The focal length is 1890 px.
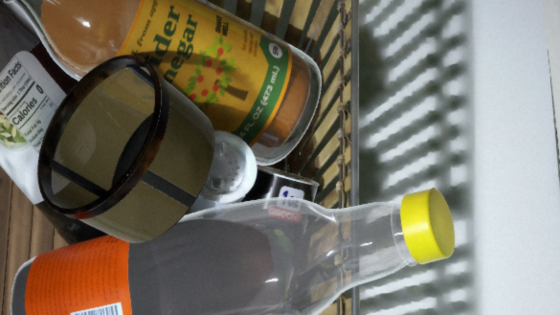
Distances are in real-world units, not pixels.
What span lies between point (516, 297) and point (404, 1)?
0.19 meters

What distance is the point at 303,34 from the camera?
1.13 m

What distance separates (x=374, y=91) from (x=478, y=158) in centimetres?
7.3

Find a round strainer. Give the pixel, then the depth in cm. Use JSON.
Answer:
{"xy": [134, 119], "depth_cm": 101.9}

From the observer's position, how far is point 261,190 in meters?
1.01

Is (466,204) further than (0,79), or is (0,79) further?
(466,204)

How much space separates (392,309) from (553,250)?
9.9 centimetres

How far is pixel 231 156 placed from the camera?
1.00 metres

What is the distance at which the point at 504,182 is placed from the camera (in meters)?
1.09

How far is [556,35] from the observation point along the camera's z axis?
111.7cm

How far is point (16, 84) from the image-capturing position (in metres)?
1.01

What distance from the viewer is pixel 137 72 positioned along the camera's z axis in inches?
38.77

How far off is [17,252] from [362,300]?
0.20 metres

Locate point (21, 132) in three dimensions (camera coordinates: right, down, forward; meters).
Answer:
(-0.138, -0.013, 1.010)

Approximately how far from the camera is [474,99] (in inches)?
43.85

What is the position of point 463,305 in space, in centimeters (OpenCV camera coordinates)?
(10.4, 8.4, 107.0)

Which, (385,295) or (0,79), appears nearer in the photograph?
(0,79)
